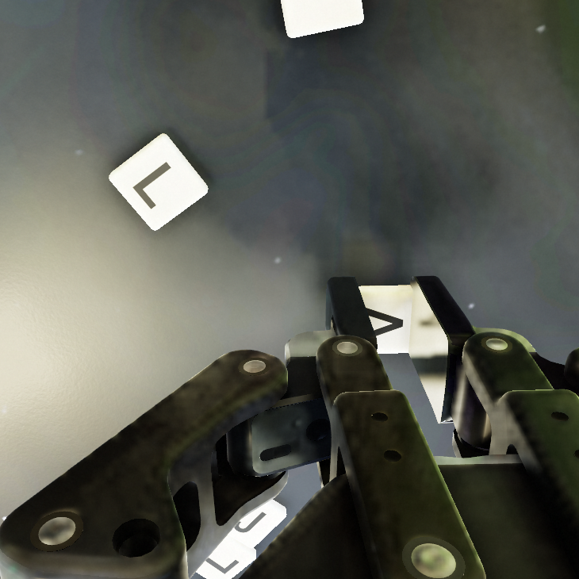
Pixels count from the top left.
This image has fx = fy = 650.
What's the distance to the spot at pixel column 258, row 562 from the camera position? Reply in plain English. I'd estimate 8.2 centimeters.
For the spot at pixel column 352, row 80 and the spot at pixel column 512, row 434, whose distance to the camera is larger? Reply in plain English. The spot at pixel column 352, row 80 is further.
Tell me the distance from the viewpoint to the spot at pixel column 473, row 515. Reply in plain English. 8.8 centimeters.
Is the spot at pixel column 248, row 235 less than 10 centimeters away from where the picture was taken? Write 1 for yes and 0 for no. 0
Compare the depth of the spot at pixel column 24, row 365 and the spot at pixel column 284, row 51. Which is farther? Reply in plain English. Looks like the spot at pixel column 24, row 365.
